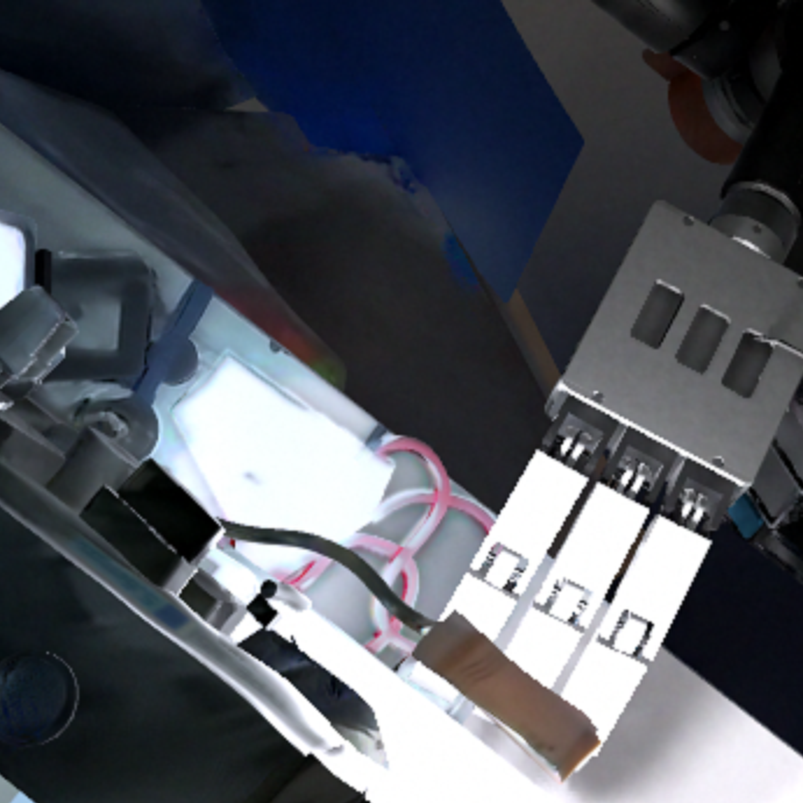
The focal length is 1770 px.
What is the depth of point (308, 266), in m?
1.427
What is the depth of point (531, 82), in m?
1.449
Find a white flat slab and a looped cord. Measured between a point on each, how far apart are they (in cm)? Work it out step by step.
White flat slab: pixel (252, 443), depth: about 100.9 cm
Looped cord: pixel (429, 455), depth: about 100.1 cm
Difference in the image plane: about 10.2 cm
Depth difference = 100.9 - 100.1 = 0.8 cm
Distance = sqrt(difference in the image plane^2 + depth difference^2) = sqrt(10.2^2 + 0.8^2) = 10.2 cm
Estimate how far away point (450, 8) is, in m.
1.452
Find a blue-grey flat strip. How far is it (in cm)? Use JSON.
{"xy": [180, 366], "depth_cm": 102.1}
